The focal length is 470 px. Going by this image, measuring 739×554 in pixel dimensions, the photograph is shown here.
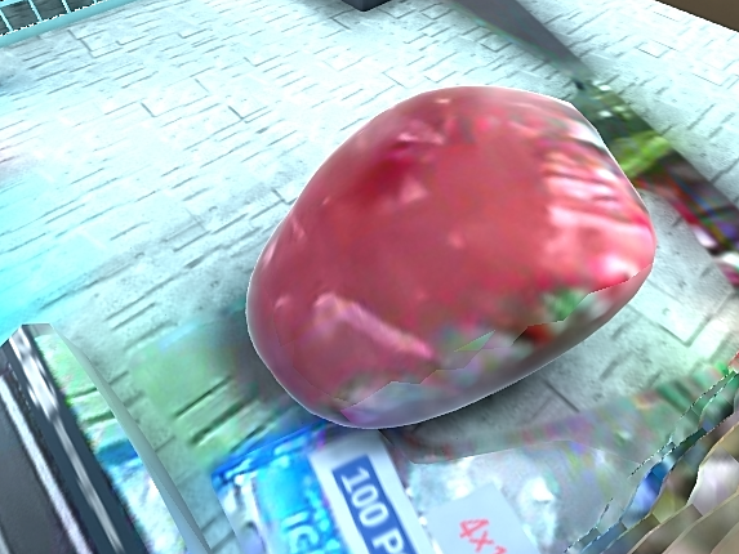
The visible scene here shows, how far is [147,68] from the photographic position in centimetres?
36.9

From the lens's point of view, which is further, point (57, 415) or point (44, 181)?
point (44, 181)

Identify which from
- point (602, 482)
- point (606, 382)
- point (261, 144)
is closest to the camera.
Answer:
point (602, 482)

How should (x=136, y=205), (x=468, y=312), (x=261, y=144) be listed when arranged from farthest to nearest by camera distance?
(x=261, y=144), (x=136, y=205), (x=468, y=312)

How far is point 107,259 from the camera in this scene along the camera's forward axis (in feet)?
0.87

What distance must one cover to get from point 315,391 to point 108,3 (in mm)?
452

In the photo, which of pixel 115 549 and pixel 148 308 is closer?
pixel 115 549

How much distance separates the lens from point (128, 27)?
40.3 centimetres

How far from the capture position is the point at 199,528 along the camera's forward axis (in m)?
0.20

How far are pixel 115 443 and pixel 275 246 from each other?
0.10m

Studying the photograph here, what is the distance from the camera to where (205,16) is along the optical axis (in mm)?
416

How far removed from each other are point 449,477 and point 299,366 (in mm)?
92

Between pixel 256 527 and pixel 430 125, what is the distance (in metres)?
0.17

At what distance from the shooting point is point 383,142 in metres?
0.17

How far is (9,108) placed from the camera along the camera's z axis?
33.7 cm

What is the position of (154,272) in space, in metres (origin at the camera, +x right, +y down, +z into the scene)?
(-0.124, -0.004, 0.262)

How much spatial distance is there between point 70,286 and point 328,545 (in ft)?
0.63

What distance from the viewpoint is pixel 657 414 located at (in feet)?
0.75

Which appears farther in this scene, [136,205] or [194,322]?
[136,205]

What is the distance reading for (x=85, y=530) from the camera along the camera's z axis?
0.541 ft

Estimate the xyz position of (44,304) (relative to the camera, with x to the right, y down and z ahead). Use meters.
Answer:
(-0.177, 0.014, 0.249)

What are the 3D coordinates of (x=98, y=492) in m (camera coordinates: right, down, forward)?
(-0.096, 0.075, 0.168)

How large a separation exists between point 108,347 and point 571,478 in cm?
22.6
